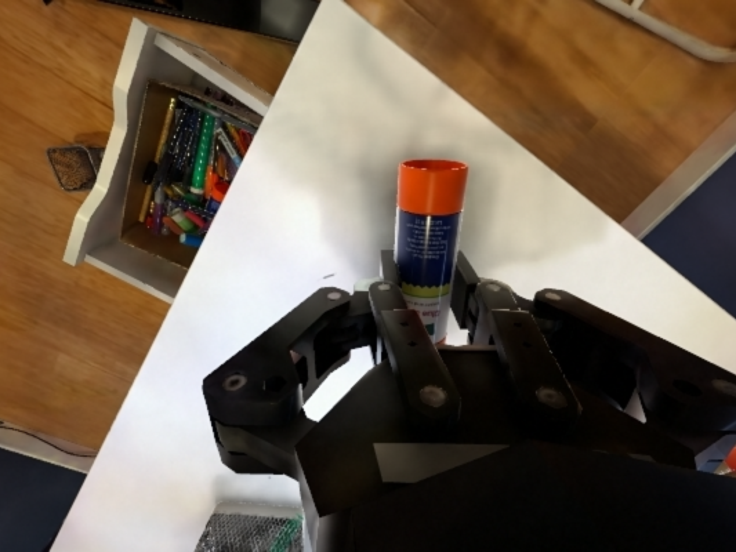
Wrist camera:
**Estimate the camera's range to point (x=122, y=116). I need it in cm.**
39.8

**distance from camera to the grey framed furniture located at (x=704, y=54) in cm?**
75.7

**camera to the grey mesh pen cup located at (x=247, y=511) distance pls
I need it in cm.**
26.1

